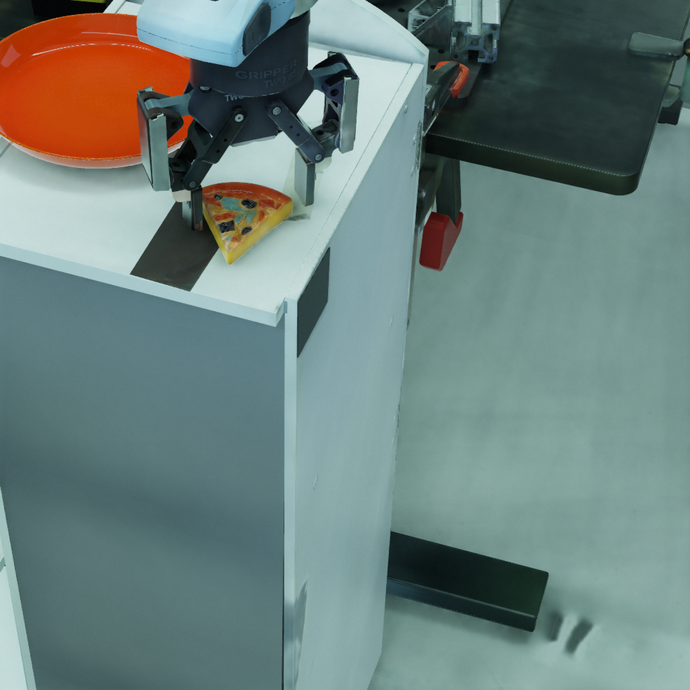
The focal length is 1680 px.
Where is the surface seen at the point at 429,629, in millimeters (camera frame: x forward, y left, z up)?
(1910, -96, -322)

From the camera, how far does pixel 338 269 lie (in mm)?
1171

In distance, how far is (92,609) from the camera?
1.399m

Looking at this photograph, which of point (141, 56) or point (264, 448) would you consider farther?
point (141, 56)

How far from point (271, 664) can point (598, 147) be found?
0.502 m

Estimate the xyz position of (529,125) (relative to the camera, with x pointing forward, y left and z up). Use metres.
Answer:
(1.411, -0.154, 0.184)

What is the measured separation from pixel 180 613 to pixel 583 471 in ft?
2.785

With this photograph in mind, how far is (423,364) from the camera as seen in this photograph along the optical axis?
2.218 m

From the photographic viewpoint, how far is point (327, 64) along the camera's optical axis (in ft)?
3.556

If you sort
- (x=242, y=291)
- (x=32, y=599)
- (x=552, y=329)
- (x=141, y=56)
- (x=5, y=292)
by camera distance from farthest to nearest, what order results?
(x=552, y=329)
(x=32, y=599)
(x=141, y=56)
(x=5, y=292)
(x=242, y=291)

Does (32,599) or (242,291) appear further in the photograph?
(32,599)

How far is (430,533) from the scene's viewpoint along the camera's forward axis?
79.18 inches

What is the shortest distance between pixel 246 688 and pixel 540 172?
0.492 m

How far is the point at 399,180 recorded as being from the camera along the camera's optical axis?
129.3 centimetres

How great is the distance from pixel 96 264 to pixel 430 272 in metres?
1.282

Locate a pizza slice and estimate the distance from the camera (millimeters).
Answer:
(233, 215), 1119 millimeters

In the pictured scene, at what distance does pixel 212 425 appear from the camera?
3.915 ft

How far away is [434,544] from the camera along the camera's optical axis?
76.40 inches
